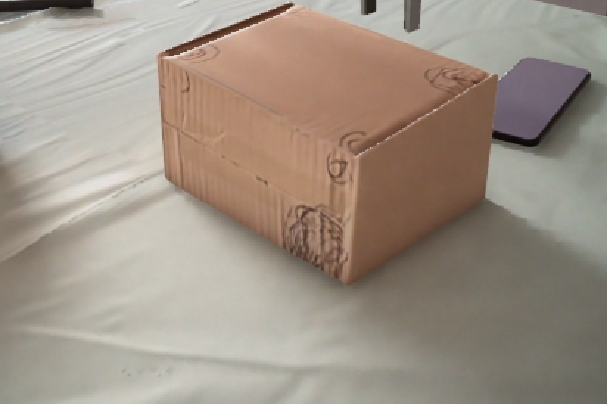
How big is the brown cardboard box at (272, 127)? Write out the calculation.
True span ≈ 25.1 cm
Edge pixels: (159, 87), (481, 201)
Span in the image = √((481 − 159)² + (201 − 87)²) = 342 px
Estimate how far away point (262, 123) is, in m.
0.64
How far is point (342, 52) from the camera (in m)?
0.70
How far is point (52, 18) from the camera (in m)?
1.09
